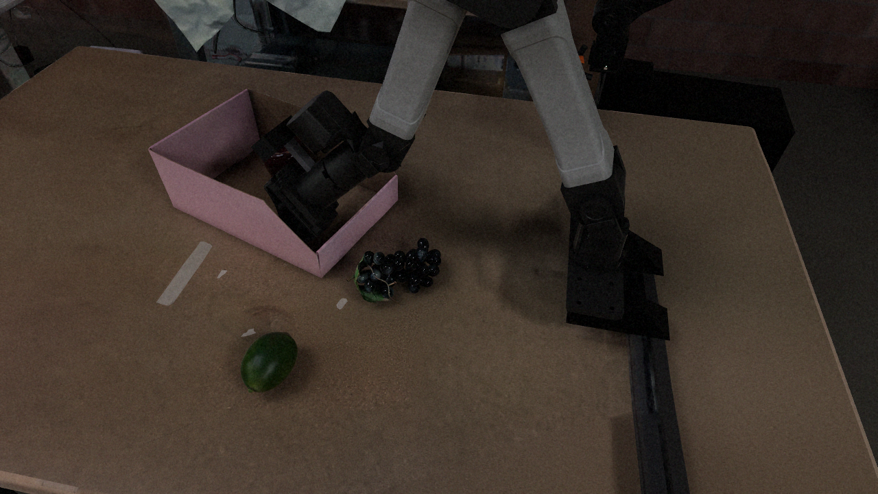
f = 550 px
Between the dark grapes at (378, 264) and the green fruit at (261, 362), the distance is 201 mm.
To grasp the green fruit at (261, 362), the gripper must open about 72 mm.
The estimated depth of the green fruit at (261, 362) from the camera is 642 mm.
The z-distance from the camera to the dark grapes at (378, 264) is 756 mm.
